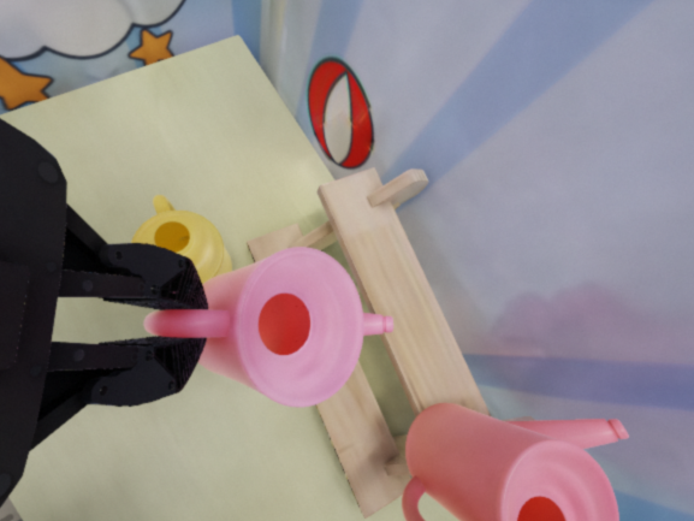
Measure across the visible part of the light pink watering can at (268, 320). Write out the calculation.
Physical size: about 12.1 cm
Endpoints: (219, 275), (341, 386)
Apparent size = sqrt((341 - 219)^2 + (386 - 275)^2) = 165 px
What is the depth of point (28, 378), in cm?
6.1
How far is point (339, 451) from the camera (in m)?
0.373
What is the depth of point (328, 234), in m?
0.368
